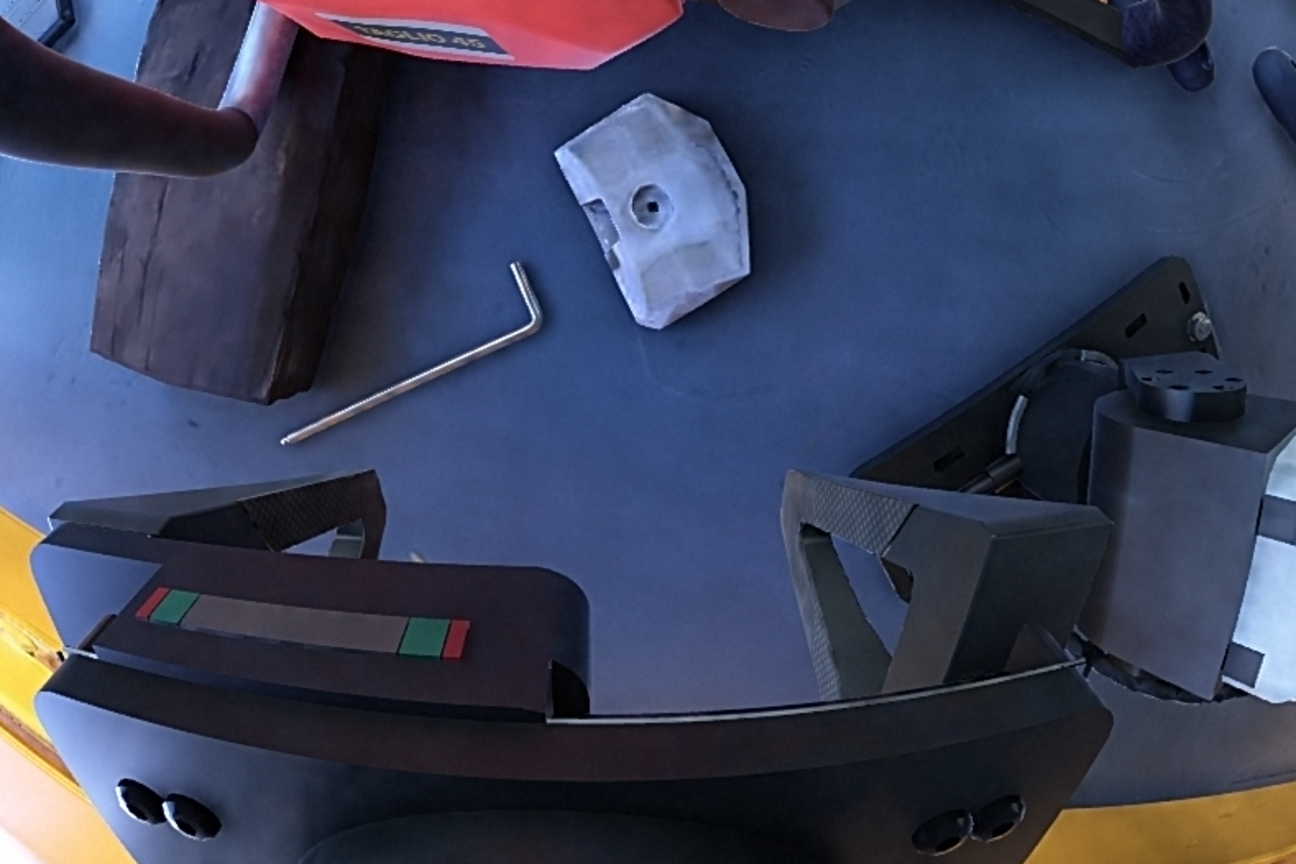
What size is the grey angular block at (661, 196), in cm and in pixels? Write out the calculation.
Physical size ≈ 8.1 cm
Edge pixels: (618, 110), (712, 298)
Size in pixels = √((712 − 618)² + (298 − 110)²) = 210 px
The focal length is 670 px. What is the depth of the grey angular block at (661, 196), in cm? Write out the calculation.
Distance = focal length × physical size / size in pixels = 670 × 8.1 / 210 = 25.8 cm
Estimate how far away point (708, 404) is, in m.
0.275
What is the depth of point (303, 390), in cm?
28.2
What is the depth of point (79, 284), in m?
0.305
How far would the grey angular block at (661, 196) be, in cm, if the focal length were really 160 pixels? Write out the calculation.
Distance = focal length × physical size / size in pixels = 160 × 8.1 / 210 = 6.2 cm
